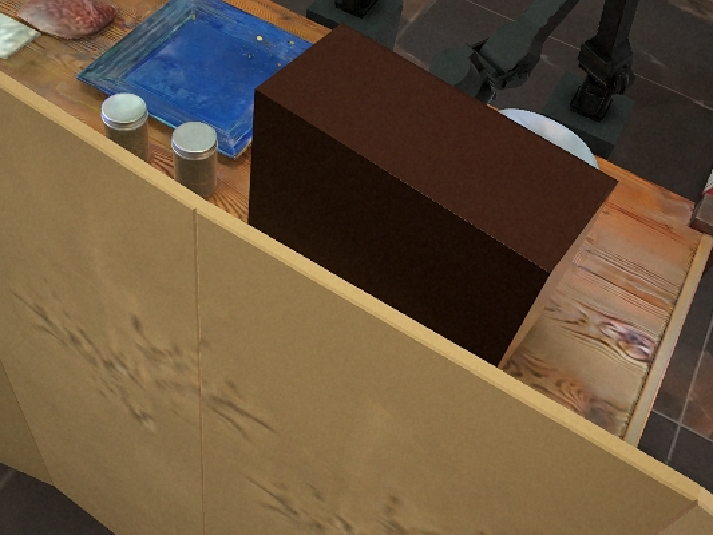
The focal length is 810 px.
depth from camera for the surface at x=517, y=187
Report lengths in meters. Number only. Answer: 0.909
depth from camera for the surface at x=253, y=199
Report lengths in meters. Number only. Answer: 1.096
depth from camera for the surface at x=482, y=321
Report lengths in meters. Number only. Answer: 0.962
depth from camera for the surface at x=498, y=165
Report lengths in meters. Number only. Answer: 0.926
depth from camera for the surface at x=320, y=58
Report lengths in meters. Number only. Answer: 0.993
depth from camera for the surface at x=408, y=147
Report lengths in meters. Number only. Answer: 0.922
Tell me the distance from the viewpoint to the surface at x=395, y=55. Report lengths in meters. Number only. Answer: 1.015
